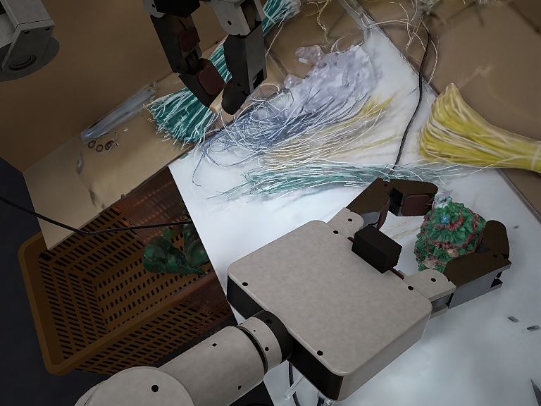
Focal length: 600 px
Question: i need the depth for the black power cord near 428,46
A rough figure will do. Don't use digits.
Answer: ninety-two centimetres

Question: Could you tell me how far apart the black power cord near 428,46 and the green tree figurine near 168,261 really are? A rough figure will do. Don't use digits.
Answer: one hundred seven centimetres

Question: Tell me the distance from the viewpoint to the green tree figurine near 168,261. A rough figure will do. Don't use digits.
Answer: one hundred seventy-five centimetres

Question: For this image, determine the depth of the translucent plastic strip near 135,105. A rough figure will do. Don't use digits.
Answer: one hundred ten centimetres

